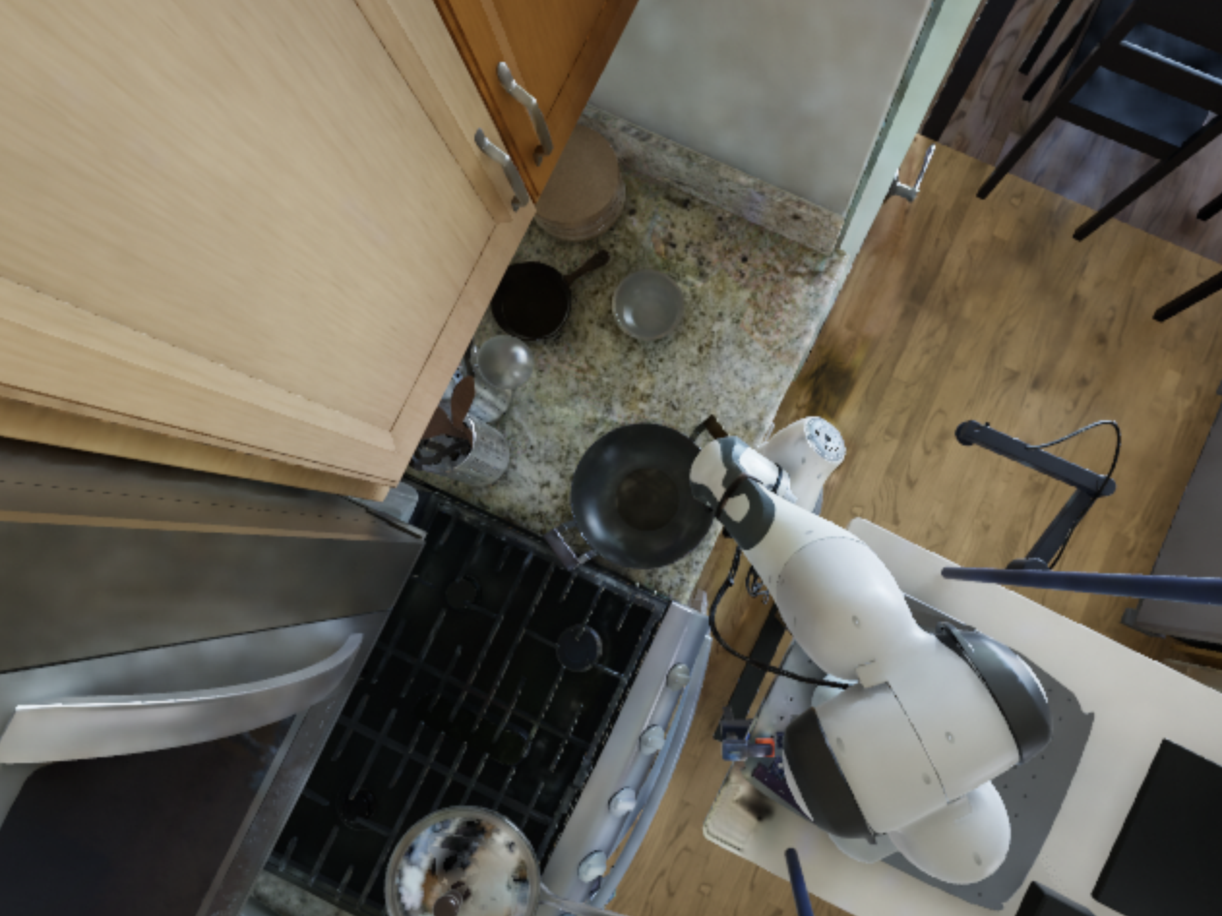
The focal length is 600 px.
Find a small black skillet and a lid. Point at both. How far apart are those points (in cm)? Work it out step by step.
Small black skillet: at (535, 299), depth ≈ 117.5 cm
Lid: at (475, 915), depth ≈ 98.4 cm
Offset across the image ≈ 108.9 cm
Depth offset = 117.5 − 98.4 = 19.1 cm
Total distance = √(offset across the image² + depth offset²) = √(108.9² + 19.1²) = 110.6 cm
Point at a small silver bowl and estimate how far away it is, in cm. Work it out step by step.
Pixel: (643, 308)
Edges: (611, 305), (683, 305)
Size in the image = 683 − 611 = 72 px
Actual size ≈ 13.6 cm
Depth = focal length × actual size / size in the image = 600 × 13.6 / 72 = 113.3 cm
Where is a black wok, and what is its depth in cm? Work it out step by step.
Pixel: (612, 490)
Edges: (633, 424), (637, 569)
Size in the image = √((637 − 633)² + (569 − 424)²) = 145 px
Actual size ≈ 26.8 cm
Depth = focal length × actual size / size in the image = 600 × 26.8 / 145 = 110.9 cm
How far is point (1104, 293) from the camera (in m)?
2.110
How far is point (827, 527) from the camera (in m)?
0.593
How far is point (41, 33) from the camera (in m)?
0.249
